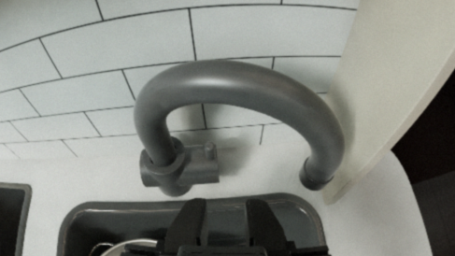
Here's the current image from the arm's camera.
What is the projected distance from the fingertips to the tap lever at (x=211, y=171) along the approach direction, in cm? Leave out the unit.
4.5
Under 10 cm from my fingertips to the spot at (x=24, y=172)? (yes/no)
No.
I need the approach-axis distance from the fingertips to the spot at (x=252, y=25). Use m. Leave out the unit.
0.024
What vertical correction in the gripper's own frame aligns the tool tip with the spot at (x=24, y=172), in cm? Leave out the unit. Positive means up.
-2.9
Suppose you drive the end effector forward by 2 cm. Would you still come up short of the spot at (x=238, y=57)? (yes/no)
Yes.
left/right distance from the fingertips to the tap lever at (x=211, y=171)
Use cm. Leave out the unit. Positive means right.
-1.2
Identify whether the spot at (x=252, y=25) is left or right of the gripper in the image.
right
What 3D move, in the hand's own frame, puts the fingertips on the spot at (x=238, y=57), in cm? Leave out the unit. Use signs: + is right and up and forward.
[0.7, 8.6, 3.7]
